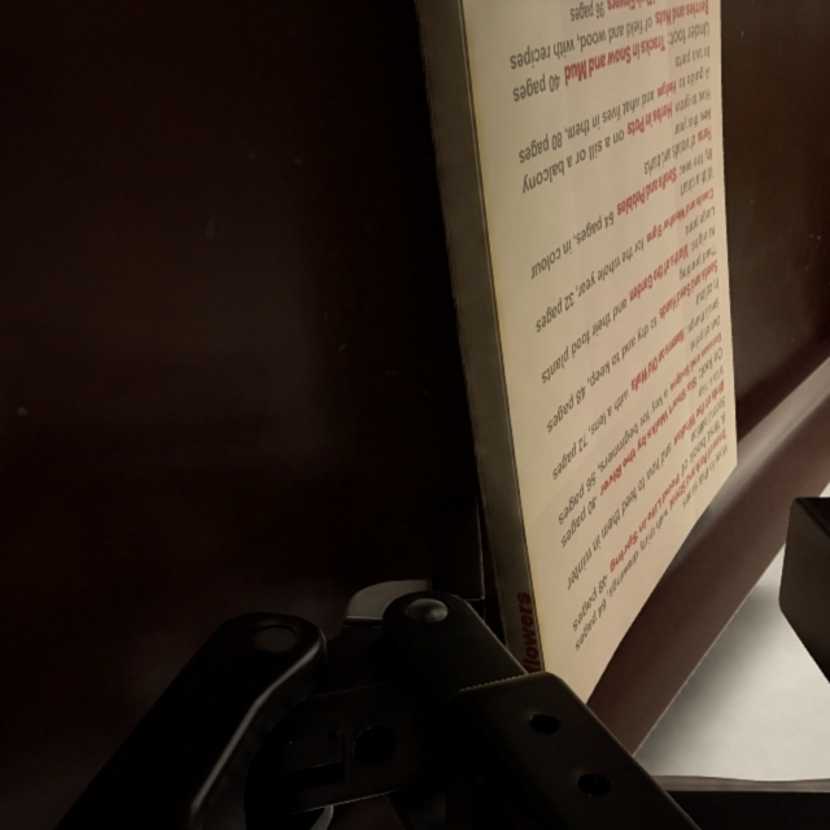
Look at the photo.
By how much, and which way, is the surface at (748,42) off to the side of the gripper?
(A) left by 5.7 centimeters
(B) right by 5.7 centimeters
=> (B)
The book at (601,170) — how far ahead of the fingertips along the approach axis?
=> 2.9 centimeters
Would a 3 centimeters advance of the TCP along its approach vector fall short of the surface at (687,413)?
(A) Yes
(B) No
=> (A)
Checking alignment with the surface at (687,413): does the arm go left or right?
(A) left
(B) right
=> (B)
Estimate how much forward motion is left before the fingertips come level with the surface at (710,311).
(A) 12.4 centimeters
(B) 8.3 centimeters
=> (B)
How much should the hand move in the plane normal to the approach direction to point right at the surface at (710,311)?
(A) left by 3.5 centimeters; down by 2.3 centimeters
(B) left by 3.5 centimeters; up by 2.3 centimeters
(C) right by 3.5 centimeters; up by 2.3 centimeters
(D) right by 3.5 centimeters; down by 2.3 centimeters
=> (C)
